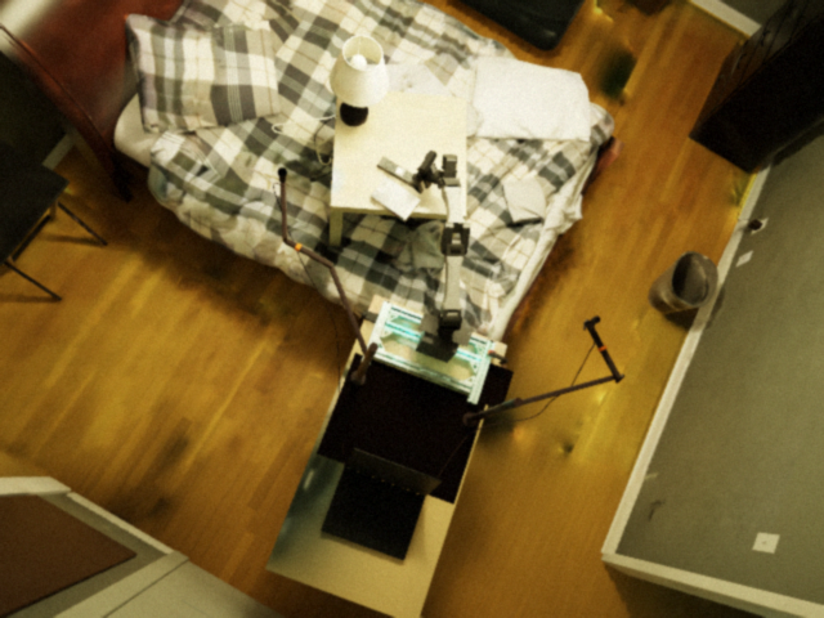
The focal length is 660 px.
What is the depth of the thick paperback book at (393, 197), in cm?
261.0
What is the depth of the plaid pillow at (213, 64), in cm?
292.0
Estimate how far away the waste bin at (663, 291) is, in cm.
368.5
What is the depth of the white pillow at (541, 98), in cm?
335.1
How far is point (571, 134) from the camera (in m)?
3.270
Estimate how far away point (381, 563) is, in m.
2.525
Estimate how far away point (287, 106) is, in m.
3.175
